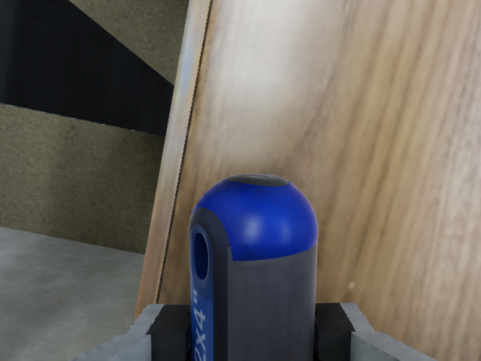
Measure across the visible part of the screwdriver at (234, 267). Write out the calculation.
Physical size ≈ 3.0 cm
Opposite edges: (188, 267), (316, 267)
Apparent size = 316 − 188 = 128 px
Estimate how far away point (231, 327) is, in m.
0.06
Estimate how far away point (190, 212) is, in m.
0.11
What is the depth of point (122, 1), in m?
0.92
